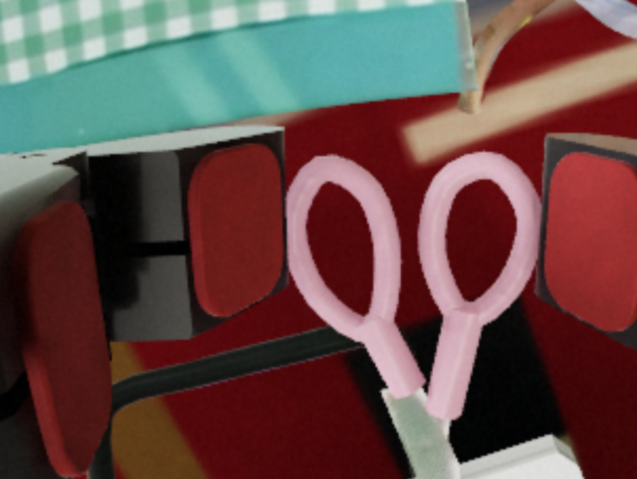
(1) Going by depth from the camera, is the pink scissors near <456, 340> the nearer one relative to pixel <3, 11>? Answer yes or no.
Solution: Yes.
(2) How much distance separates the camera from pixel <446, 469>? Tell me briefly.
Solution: Pixel <446, 469> appears at a camera distance of 17.8 centimeters.
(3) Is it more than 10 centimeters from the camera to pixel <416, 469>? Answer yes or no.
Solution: Yes.
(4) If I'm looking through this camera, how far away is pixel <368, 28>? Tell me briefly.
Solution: The camera is separated from pixel <368, 28> by 26.8 centimeters.
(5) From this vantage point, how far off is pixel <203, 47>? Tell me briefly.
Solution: The distance from the camera to pixel <203, 47> is 27.5 centimeters.
